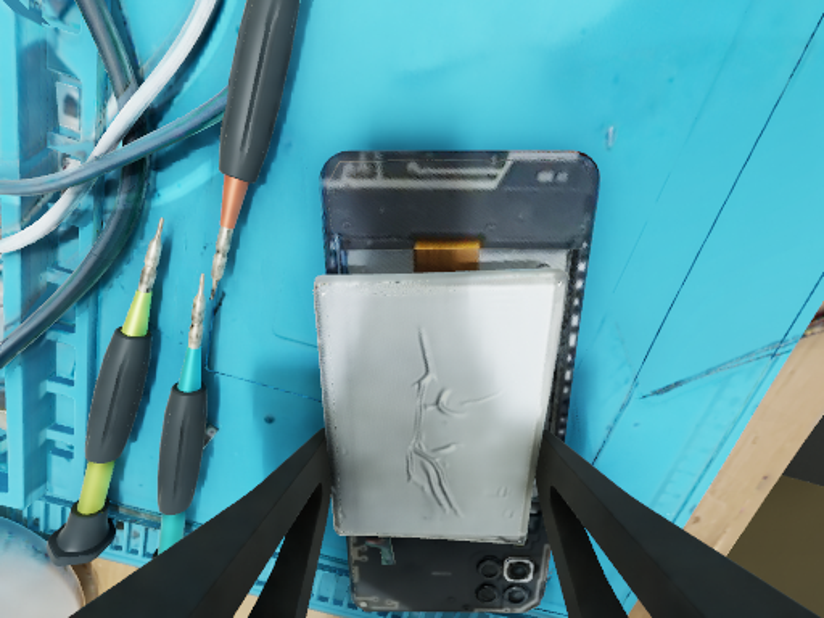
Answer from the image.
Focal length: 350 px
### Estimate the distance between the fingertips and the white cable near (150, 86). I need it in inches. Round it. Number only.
5

